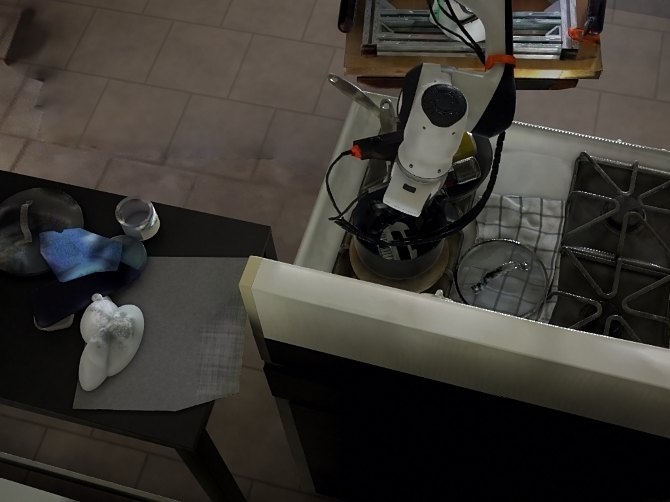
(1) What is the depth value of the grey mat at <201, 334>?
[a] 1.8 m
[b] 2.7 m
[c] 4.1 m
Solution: a
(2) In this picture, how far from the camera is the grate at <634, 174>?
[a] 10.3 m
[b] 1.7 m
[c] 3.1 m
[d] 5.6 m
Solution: b
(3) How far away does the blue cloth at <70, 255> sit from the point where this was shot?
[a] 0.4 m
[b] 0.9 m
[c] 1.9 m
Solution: c
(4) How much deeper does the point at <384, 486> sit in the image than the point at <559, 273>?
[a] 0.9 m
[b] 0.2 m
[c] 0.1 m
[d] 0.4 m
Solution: d
